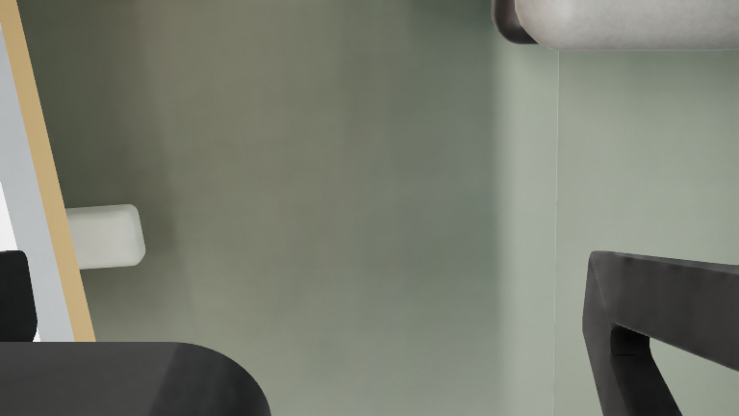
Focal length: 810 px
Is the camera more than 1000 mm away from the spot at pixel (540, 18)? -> No
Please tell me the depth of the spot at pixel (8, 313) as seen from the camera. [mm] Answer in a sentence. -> The spot at pixel (8, 313) sits about 123 mm away.
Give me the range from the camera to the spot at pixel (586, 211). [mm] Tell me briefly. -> Roughly 846 mm.
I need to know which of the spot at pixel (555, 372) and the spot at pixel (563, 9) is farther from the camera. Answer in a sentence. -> The spot at pixel (555, 372) is the farther one.
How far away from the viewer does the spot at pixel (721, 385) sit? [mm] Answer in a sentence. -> Its depth is about 920 mm.
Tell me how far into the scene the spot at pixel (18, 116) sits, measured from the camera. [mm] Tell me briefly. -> 237 mm or so.
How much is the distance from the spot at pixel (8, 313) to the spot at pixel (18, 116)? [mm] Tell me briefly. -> approx 130 mm
